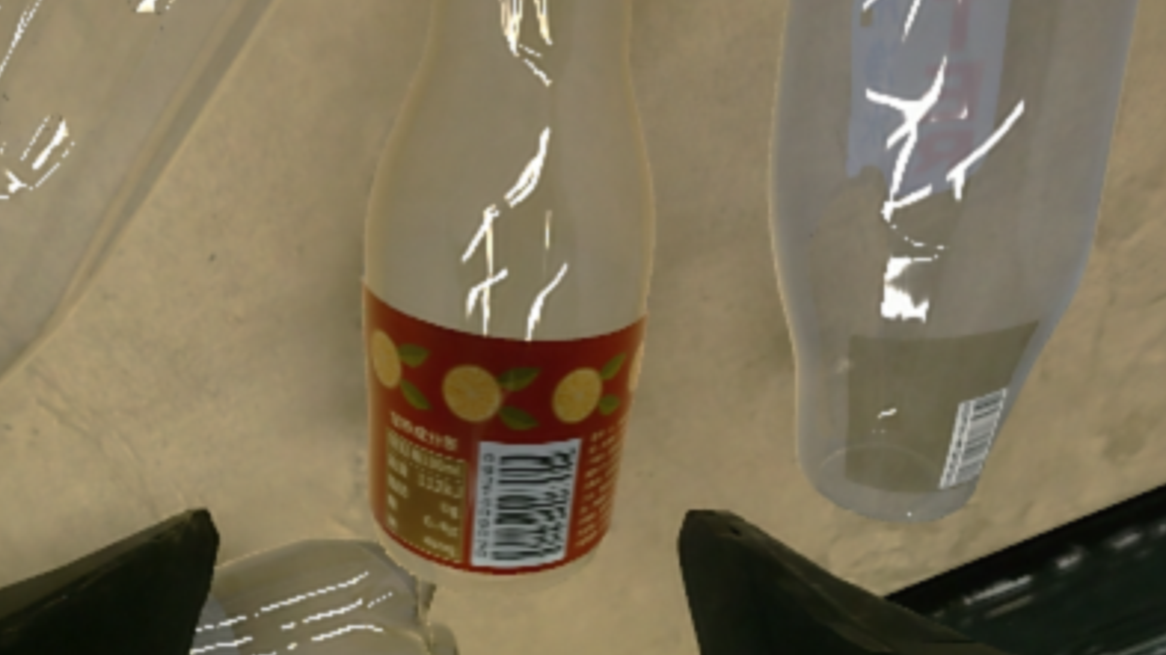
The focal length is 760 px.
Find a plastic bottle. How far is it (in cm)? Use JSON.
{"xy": [541, 57], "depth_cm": 12.5}
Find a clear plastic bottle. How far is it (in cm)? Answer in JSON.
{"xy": [959, 114], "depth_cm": 13.0}
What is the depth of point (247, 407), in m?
0.20
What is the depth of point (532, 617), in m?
0.25
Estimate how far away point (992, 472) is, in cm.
24.3
